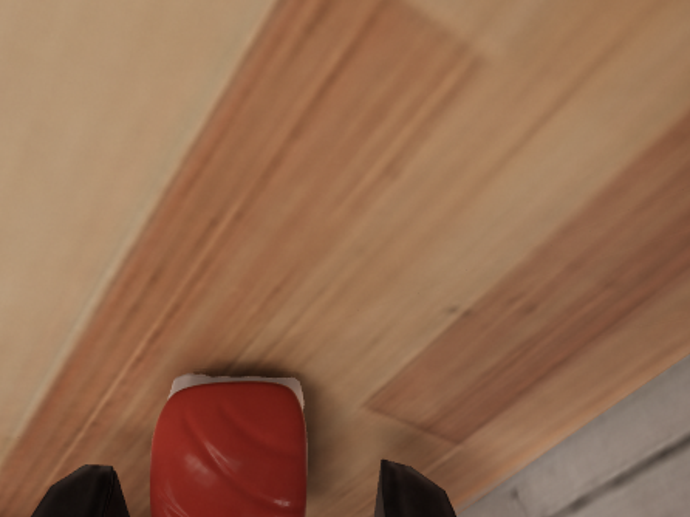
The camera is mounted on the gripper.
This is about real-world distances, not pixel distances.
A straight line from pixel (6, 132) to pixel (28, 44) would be 15 millimetres long.
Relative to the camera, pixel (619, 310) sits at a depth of 113 millimetres.
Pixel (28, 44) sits 71 millimetres from the camera.
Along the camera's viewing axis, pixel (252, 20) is 72 millimetres out.
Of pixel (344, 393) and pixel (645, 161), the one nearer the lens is pixel (645, 161).
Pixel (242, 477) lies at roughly 99 millimetres from the camera.
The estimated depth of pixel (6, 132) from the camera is 79 millimetres.
